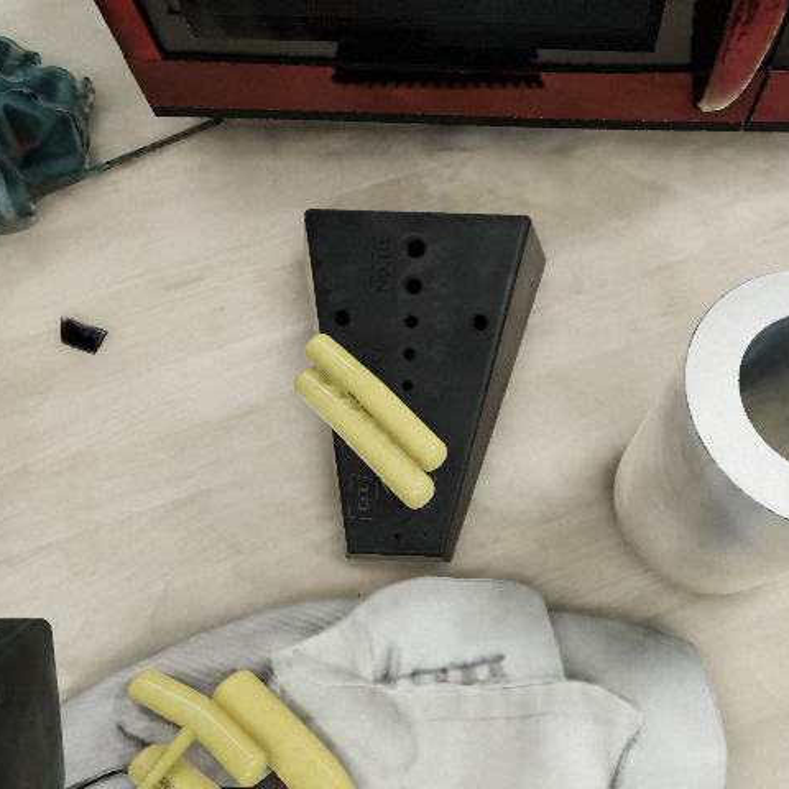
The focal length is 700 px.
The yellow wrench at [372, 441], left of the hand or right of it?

left

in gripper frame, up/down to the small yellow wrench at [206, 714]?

down by 5.3in

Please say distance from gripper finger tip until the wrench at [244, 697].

10.6in

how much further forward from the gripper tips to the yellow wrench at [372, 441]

7.5in

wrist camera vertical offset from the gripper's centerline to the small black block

up by 0.8in

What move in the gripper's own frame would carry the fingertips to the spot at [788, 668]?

right by 6.0in, down by 5.5in and forward by 9.8in

